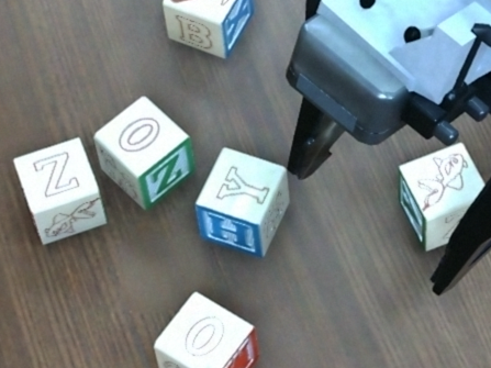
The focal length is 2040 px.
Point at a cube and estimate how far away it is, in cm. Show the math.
Location: (226, 197)
Endpoints: (227, 247), (257, 158)
Apparent size = sqrt((257 - 227)**2 + (247 - 158)**2) = 94 px
Physical size ~ 4.2 cm
Distance from the camera = focal length * physical size / apparent size = 2040 * 4.2 / 94 = 91.1 cm
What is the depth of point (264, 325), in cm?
86.9
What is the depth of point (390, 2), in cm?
66.2
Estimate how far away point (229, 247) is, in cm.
88.8
